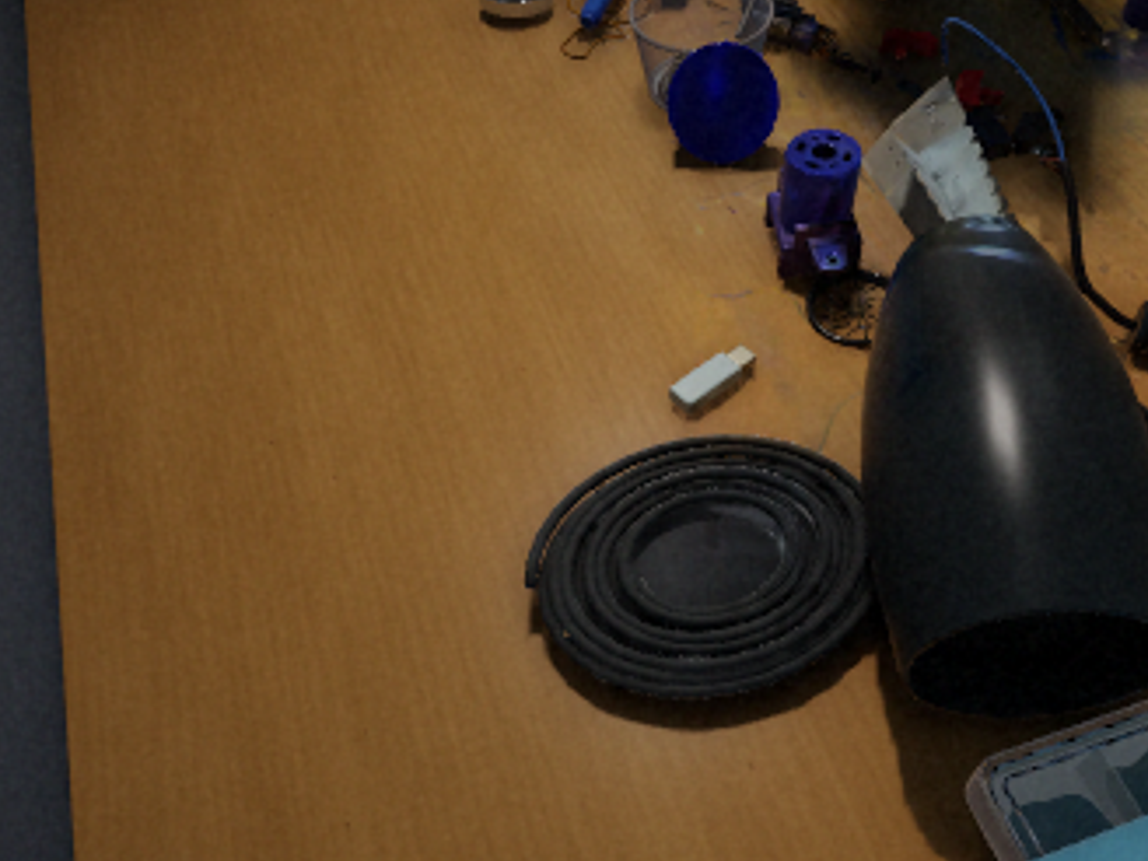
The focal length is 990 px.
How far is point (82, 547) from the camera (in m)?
0.34
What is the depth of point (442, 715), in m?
0.30
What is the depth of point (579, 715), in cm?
30.3
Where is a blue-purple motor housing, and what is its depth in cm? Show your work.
Location: (827, 243)
Opposite edges: (810, 130), (815, 272)
Span in the image = √((815 − 810)² + (272 − 130)²) = 142 px
True span ≈ 5.2 cm
Depth = focal length × true span / span in the image = 990 × 5.2 / 142 = 36.3 cm
